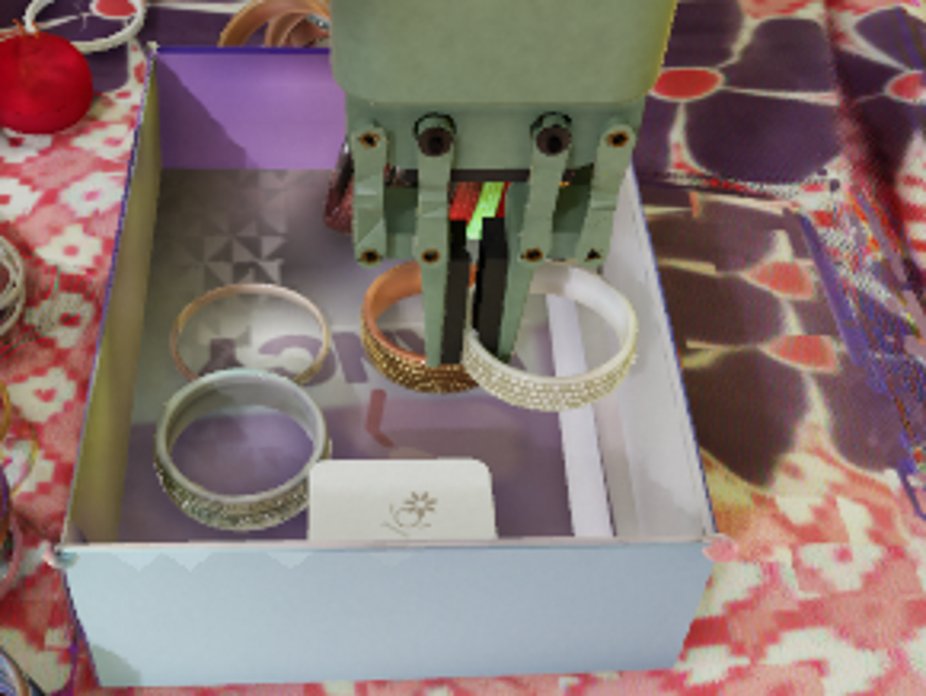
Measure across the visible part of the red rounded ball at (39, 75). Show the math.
Physical size ≈ 5.0 cm
Edge pixels: (19, 133), (54, 35)
Size in pixels = √((54 − 19)² + (133 − 35)²) = 104 px
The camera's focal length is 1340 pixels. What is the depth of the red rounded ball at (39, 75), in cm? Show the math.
Depth = focal length × physical size ÷ size in pixels = 1340 × 5.0 ÷ 104 = 64.4 cm
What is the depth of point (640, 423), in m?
0.50
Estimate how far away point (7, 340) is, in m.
0.57
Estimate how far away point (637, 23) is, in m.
0.36
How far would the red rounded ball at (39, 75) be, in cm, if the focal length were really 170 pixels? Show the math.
Depth = focal length × physical size ÷ size in pixels = 170 × 5.0 ÷ 104 = 8.2 cm
